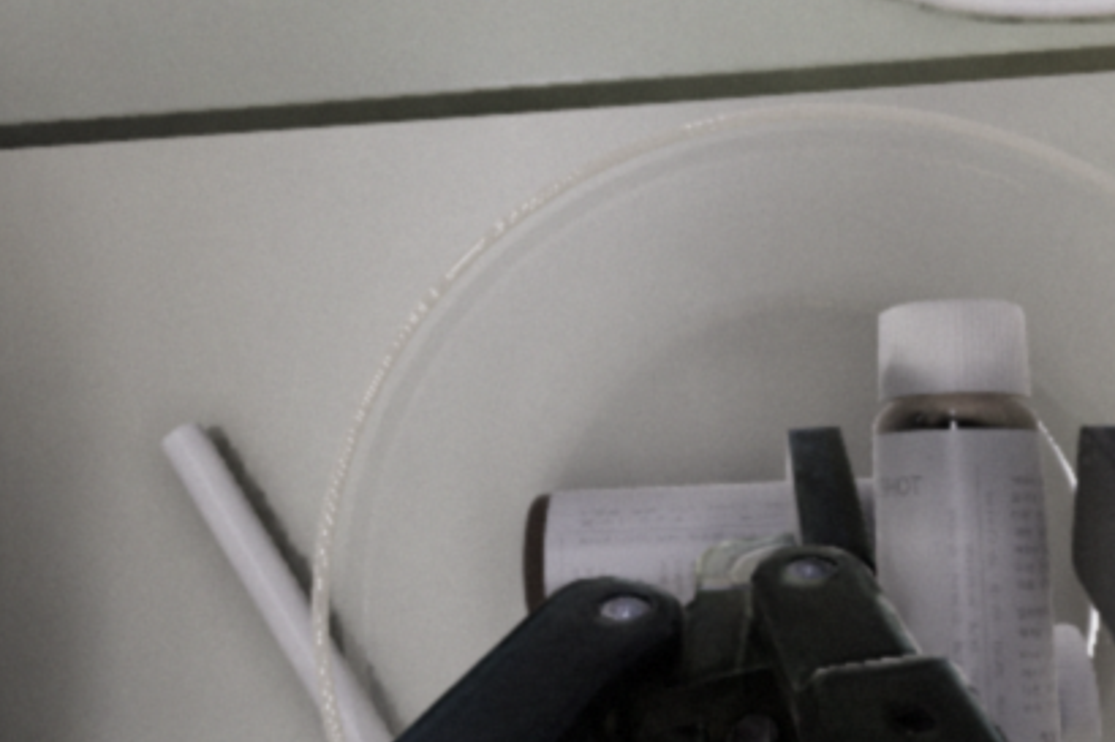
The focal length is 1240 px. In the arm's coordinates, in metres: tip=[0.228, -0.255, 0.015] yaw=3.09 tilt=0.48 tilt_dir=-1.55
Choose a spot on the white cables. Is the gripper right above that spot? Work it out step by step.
White cables: pixel (267, 585)
Going straight down, the gripper lands at: (934, 498)
Offset right in the picture ≈ -0.111 m
Offset up in the picture ≈ -0.012 m
Picture right, in the arm's axes = (cos(yaw), sin(yaw)) = (cos(3.09), sin(3.09)) = (-0.999, 0.052)
Picture up, in the arm's axes = (-sin(yaw), cos(yaw)) = (-0.052, -0.999)
Move = offset right × picture right + offset up × picture up = -0.111 × (-0.999, 0.052) + (-0.012) × (-0.052, -0.999) = (0.112, 0.006) m
Target = tip + move = (0.228, -0.255) + (0.112, 0.006) = (0.340, -0.249) m
Length of the move = √(0.112² + 0.006²) = 0.112 m
Lined up (within 0.02 m)? 0.112 ≥ 0.02, so no
